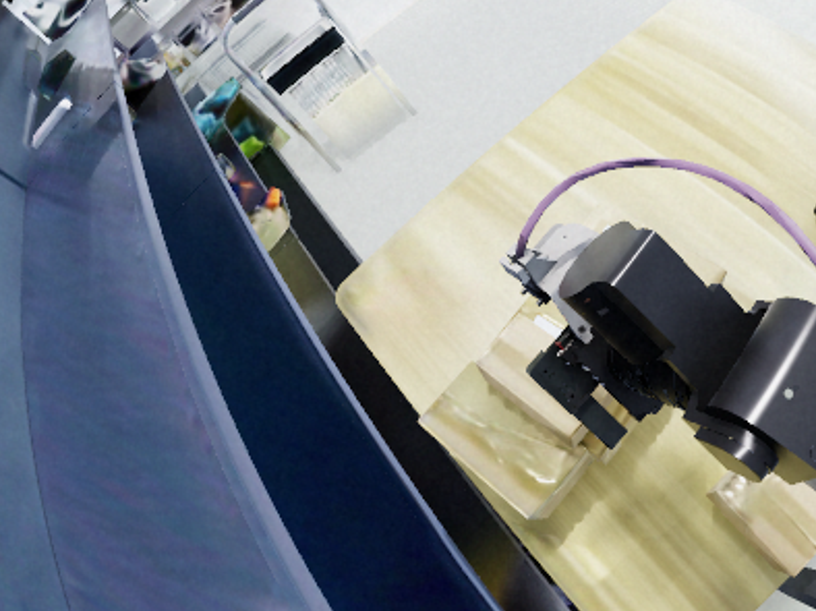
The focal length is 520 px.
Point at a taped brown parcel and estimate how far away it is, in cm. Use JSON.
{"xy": [525, 469], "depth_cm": 55.1}
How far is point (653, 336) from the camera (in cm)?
25.1
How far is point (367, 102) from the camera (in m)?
1.876
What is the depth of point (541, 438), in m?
0.562
